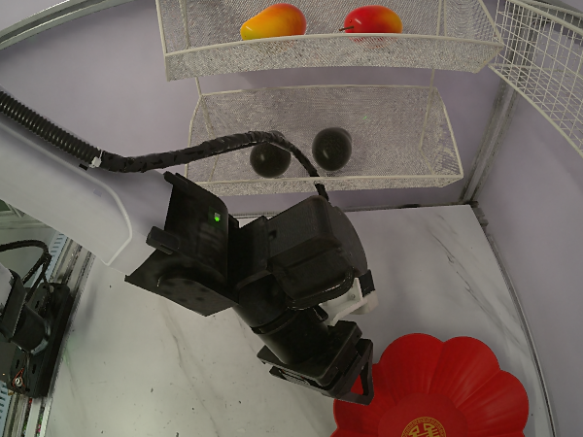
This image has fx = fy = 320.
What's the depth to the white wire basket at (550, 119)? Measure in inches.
7.5 inches

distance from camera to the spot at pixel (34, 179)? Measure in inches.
5.4 inches

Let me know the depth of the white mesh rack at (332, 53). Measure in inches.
10.3 inches

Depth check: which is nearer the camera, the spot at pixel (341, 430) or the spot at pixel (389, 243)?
the spot at pixel (341, 430)

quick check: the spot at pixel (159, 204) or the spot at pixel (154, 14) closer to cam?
the spot at pixel (159, 204)

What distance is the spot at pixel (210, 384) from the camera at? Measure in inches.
14.5 inches

